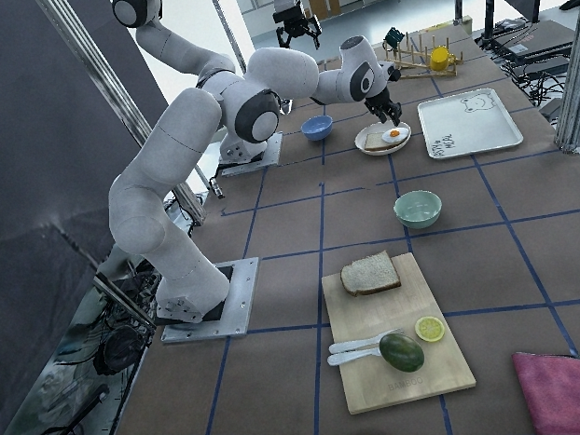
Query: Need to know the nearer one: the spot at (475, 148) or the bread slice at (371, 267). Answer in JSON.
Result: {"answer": "bread slice at (371, 267)"}
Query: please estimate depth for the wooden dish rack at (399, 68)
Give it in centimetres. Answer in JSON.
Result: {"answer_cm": 166.1}
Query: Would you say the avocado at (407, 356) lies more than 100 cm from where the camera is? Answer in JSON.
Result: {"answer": false}
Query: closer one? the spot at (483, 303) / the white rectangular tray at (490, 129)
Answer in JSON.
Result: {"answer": "spot at (483, 303)"}
